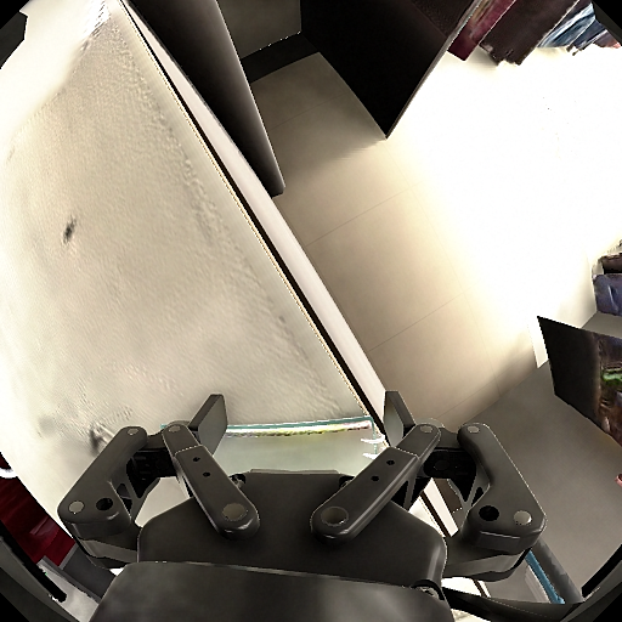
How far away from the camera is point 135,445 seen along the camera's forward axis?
9.0 cm

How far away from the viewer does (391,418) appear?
0.420ft

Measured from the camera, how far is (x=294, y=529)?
0.060 meters

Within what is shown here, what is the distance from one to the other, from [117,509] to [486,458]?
0.379ft

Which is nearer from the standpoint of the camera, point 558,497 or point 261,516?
point 261,516

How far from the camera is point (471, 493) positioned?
0.249 ft

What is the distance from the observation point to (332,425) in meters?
0.148

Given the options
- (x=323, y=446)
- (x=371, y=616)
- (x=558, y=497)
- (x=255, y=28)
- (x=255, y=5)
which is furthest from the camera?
(x=255, y=28)

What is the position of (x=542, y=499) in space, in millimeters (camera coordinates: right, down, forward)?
(1021, 834, 786)

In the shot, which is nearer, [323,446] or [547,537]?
[323,446]

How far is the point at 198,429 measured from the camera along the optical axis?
111 mm

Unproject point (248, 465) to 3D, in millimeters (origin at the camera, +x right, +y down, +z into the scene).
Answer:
(-36, 89, 147)

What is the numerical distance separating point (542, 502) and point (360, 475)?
1.457 meters

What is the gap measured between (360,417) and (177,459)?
0.099 m

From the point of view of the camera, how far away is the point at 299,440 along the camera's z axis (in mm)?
143

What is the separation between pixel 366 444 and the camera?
0.144 meters

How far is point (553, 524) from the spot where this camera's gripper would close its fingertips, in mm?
1384

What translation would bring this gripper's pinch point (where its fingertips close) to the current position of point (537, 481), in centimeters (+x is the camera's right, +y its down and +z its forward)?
(105.9, 74.4, 72.2)

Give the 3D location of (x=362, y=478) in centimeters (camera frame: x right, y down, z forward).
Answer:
(1.5, 4.8, 7.2)

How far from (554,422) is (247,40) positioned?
2617mm

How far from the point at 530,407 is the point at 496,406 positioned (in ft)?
0.793

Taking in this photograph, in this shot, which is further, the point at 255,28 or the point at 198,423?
the point at 255,28

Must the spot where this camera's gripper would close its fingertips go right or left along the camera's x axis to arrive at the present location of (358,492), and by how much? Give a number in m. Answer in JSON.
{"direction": "right", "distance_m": 0.016}

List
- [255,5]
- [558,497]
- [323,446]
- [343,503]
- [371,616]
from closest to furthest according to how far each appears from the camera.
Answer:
[371,616] → [343,503] → [323,446] → [558,497] → [255,5]

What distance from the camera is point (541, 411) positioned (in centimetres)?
121.3

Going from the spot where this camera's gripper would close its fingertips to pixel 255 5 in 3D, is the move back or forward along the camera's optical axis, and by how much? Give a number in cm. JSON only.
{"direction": "forward", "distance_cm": 63.0}

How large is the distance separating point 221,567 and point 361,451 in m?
0.131
